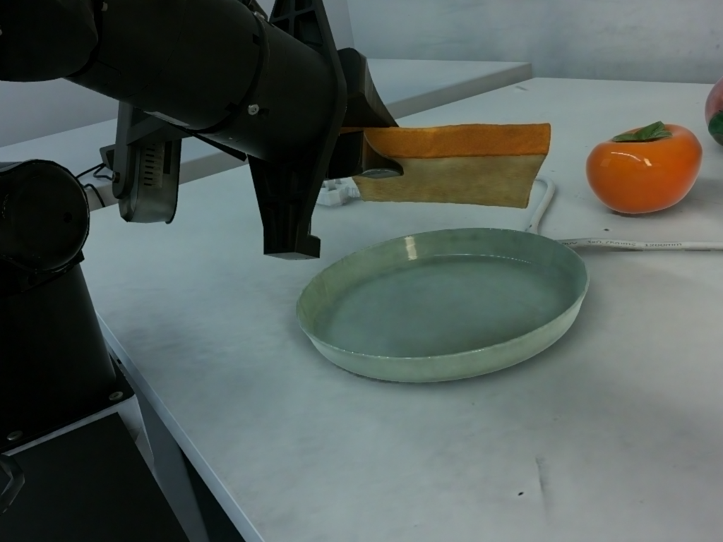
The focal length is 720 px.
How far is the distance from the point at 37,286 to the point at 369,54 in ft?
4.248

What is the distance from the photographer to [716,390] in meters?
0.343

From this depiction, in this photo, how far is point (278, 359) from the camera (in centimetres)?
44.4

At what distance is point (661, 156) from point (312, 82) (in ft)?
1.041

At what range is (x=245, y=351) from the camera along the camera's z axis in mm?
460

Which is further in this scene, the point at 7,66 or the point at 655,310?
the point at 655,310

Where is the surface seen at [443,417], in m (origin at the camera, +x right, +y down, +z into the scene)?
(0.041, 0.074, 0.360)

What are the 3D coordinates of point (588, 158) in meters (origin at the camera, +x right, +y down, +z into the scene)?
(0.178, -0.088, 0.562)

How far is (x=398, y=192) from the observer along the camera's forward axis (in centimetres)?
47.4

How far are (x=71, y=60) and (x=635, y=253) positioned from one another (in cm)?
39.2

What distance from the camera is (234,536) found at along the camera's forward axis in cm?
138.7

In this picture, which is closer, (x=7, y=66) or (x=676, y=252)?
(x=7, y=66)

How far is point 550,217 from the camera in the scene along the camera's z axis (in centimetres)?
58.5

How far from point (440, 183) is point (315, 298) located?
0.381ft

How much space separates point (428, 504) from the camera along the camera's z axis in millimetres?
306

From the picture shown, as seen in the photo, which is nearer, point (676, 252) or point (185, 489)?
point (676, 252)

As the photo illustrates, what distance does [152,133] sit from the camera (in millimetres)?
324
